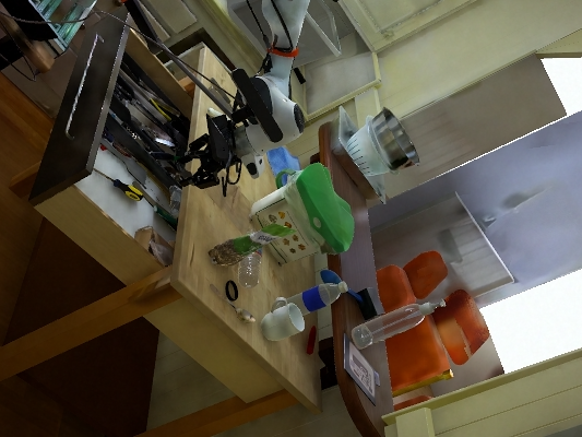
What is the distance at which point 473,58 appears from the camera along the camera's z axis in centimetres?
294.5

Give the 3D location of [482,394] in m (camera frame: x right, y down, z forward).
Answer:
(0.496, 0.457, 2.037)

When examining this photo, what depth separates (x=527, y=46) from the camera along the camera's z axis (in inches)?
110.61

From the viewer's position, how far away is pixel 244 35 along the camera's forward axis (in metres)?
2.985

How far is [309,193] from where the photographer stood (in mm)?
2244

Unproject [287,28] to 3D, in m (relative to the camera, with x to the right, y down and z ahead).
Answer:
(-0.008, -0.445, 1.852)

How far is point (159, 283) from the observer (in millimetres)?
1927

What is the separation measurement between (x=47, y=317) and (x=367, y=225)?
112.1cm

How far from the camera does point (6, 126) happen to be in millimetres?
2993

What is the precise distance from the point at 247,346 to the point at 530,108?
5.055ft

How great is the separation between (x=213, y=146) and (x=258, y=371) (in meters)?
0.689

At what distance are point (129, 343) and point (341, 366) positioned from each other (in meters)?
0.864

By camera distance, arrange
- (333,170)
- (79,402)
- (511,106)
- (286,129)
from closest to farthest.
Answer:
(286,129) < (79,402) < (333,170) < (511,106)

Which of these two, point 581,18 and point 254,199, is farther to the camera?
point 581,18

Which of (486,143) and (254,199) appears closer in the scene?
(254,199)

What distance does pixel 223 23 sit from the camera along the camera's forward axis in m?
2.937

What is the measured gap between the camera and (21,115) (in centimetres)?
310.1
